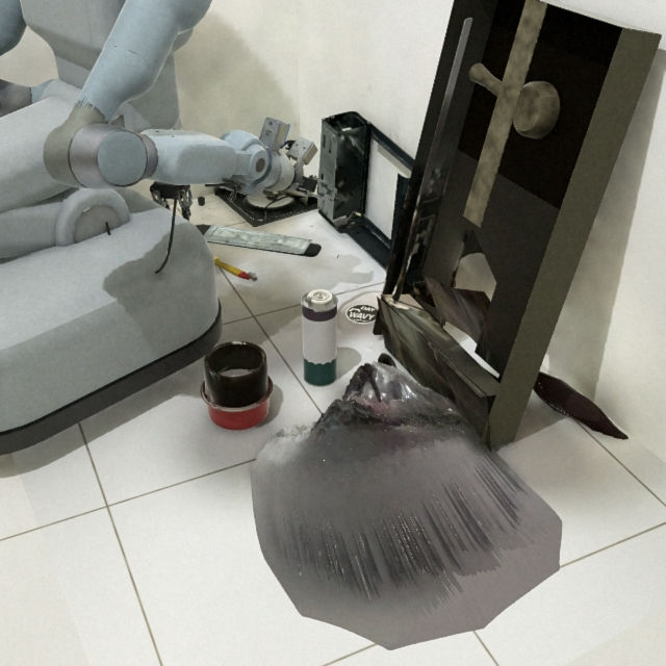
the grey plastic bag at (382, 478) depth estimate:
1.38 metres
3D distance between the black red cylinder at (227, 399) and the spot at (418, 615):
0.51 metres
camera depth of the white green can at (326, 360):
1.62 metres
far object the spot at (418, 615) vs the spot at (365, 405):
The spot at (365, 405)
the spot at (469, 483) range from camera:
1.40 metres
the black red cylinder at (227, 399) distance to camera:
1.51 metres
distance camera to the spot at (266, 400):
1.56 metres
Distance (the grey plastic bag at (382, 478), the white green can at (326, 360)):
0.31 metres
